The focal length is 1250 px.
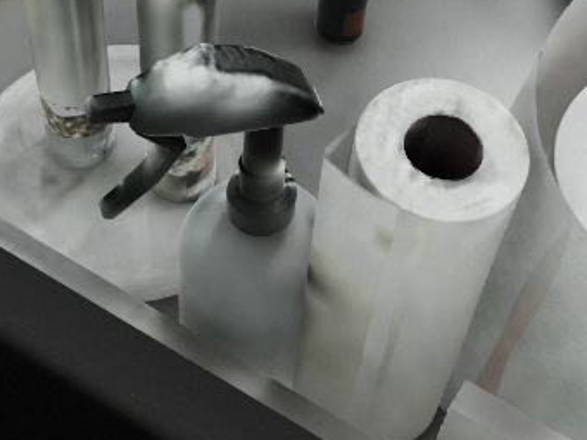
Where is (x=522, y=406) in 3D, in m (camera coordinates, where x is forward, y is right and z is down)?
(0.730, 0.134, 0.109)

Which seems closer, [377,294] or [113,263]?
[377,294]

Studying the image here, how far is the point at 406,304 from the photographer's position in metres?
0.660

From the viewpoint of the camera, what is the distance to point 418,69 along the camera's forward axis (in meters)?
1.006

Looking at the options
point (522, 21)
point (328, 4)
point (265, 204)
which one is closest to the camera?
point (265, 204)

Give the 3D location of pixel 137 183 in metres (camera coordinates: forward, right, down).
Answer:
(0.651, -0.081, -0.019)

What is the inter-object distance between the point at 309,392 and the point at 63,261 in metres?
0.178

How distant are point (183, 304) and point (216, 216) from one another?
7.4cm

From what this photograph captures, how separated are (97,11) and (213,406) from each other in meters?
0.263

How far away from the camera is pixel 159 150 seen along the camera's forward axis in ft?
2.098

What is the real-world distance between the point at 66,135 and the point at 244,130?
300mm

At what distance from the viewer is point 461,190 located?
60.2cm

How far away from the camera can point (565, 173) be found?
60.7cm

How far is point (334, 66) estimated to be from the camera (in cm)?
100.2

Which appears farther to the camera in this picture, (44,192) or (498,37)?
(498,37)

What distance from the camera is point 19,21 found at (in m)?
1.006

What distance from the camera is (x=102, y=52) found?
844mm
